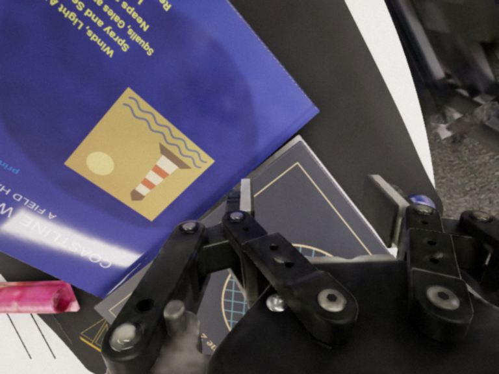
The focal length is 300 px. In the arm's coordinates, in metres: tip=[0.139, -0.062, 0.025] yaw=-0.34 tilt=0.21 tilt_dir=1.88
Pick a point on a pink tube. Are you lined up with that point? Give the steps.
Pink tube: pixel (17, 302)
Spot straight below the gripper: (301, 169)
Gap right in the image ≈ -0.285 m
Gap up in the image ≈ -0.140 m
Image right, in the arm's axes = (cos(yaw), sin(yaw)) = (cos(-0.34), sin(-0.34)) = (0.943, -0.333)
Image up, in the arm's axes = (-sin(yaw), cos(yaw)) = (0.333, 0.943)
Move = gap right × image right + gap up × image up = -0.285 × (0.943, -0.333) + (-0.140) × (0.333, 0.943) = (-0.315, -0.037) m
New position = tip + move = (0.139, -0.062) + (-0.315, -0.037) = (-0.176, -0.099) m
Distance to move = √((-0.315)² + (-0.037)²) = 0.317 m
Lined up (within 0.02 m)? 0.317 ≥ 0.02, so no
